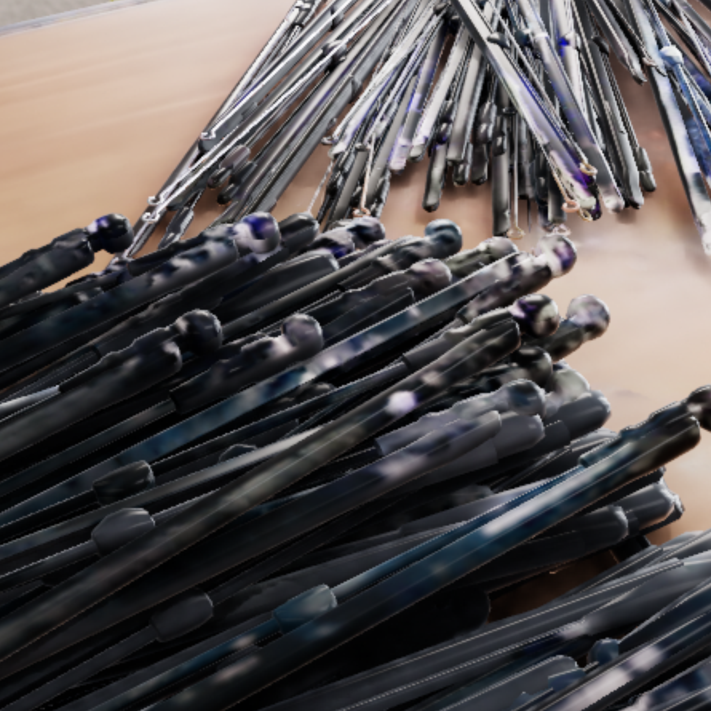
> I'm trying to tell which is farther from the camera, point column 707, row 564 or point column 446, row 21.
Farther: point column 446, row 21
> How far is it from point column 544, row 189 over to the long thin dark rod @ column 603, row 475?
That's roughly 158 millimeters.
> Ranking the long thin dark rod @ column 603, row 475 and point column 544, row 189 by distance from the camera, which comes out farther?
The more distant is point column 544, row 189.
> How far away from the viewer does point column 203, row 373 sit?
It's 297 millimeters away.
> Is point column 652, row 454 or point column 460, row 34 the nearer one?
Point column 652, row 454, I think.
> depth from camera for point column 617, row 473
The depth is 277 millimeters.
